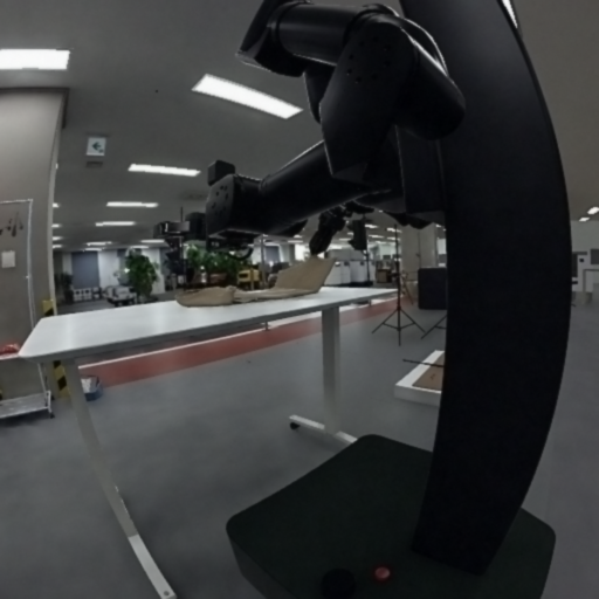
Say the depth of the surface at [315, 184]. 11.5in
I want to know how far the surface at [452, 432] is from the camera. 14.8in
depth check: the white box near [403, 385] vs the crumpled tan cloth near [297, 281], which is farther the white box
